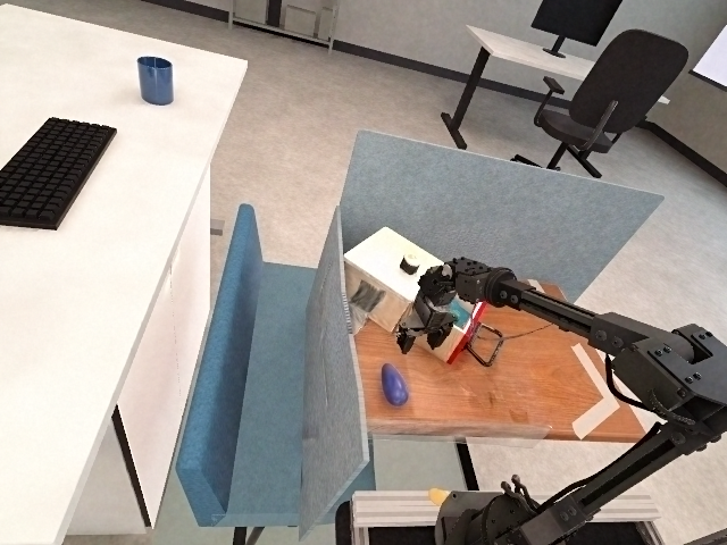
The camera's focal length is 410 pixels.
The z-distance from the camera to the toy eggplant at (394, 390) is sixty-four centimetres.
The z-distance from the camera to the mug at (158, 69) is one hundred one centimetres.
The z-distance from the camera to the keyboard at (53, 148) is eighty centimetres.
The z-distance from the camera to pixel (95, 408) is forty-nine centimetres.
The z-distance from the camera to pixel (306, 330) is ninety-five centimetres.
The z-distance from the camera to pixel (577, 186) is eighty-four centimetres.
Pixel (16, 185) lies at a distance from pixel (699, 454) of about two hundred twenty-nine centimetres.
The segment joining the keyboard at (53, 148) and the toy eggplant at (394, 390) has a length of eighty centimetres.
